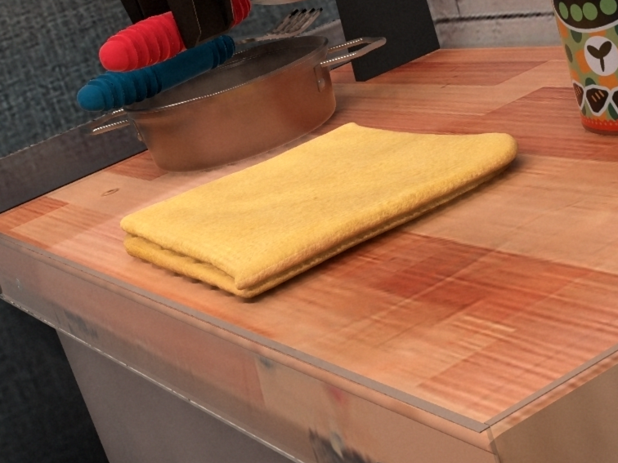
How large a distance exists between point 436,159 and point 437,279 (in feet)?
0.299

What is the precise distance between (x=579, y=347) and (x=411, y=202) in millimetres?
127

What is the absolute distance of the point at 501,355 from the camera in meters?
0.298

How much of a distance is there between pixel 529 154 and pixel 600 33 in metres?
0.050

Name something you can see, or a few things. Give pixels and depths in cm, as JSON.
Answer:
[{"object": "spoon", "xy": [136, 46], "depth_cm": 53.5}, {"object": "yellow cloth", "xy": [372, 183], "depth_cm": 43.1}, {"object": "pot", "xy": [257, 104], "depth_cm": 56.2}, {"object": "fork", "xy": [215, 51], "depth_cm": 61.3}]

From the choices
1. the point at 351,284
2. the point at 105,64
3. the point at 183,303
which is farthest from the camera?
the point at 105,64

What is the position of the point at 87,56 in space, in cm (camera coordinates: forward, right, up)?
(64.6, -11.3, 8.9)

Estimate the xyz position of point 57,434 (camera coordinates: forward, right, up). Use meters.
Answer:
(0.668, -0.132, -0.107)

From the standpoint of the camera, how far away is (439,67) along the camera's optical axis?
0.632 metres

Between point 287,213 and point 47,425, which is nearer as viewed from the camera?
point 287,213

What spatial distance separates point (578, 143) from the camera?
0.439 meters

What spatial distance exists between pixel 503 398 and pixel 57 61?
0.416 metres

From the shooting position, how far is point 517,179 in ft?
1.384

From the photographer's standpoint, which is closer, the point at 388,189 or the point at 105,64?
the point at 388,189

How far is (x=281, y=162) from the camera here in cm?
49.1

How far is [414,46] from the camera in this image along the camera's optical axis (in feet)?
2.190

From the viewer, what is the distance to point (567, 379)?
26.7 centimetres

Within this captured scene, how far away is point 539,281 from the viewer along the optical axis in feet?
1.095
